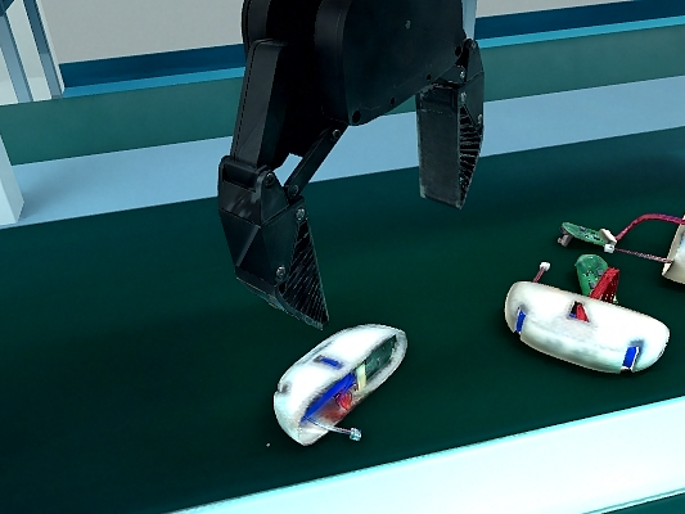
Query: How far into the scene is the white shell located at [300, 398], counting from the camera? (in inches) Number only.
Result: 13
Query: Give me the direct distance from the flat cable located at [613, 282] to the white shell located at [300, 398]. (in inches) Number only.
Result: 9
Query: Given the green circuit board located at [577, 230] and the flat cable located at [613, 282], return the one farther from the camera.
Result: green circuit board
Query: If you stretched a string from pixel [559, 314] straight to the green circuit board located at [577, 230], how long would it be? (in inches) Number only.
Result: 5
Query: How much distance separates the camera from pixel [486, 309]? (in inches) Number only.
Result: 17
Query: How far from the camera would you say pixel [539, 81] is? (in inches) Number only.
Result: 32
Query: depth from camera for pixel [206, 226]
(in inches) Number only.
Result: 21
Query: Which has the larger distance to the camera, pixel [414, 443] or pixel [654, 30]?
Result: pixel [654, 30]
